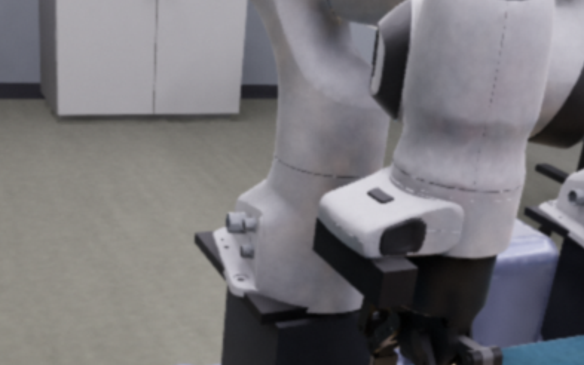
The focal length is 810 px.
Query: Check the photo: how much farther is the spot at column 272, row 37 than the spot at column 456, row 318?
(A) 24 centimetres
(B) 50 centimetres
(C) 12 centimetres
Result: A
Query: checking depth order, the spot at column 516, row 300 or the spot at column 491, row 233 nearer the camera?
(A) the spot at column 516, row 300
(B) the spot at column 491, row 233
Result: B
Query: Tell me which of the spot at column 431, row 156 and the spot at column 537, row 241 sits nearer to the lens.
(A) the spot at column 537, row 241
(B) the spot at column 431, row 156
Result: B
